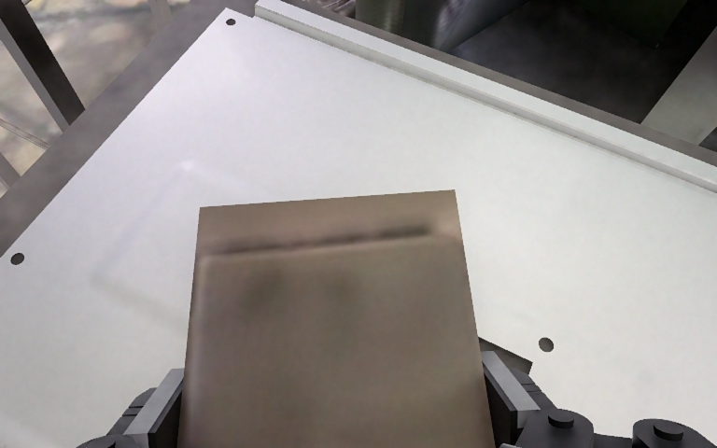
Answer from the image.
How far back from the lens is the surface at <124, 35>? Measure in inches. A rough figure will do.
41 inches

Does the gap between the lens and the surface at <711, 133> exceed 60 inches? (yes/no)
no

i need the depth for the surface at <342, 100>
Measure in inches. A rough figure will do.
8 inches

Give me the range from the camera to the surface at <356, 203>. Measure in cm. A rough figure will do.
15 centimeters

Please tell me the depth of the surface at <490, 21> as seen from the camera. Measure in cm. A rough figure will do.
89 centimeters

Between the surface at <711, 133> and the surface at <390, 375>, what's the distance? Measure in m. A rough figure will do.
1.06 meters

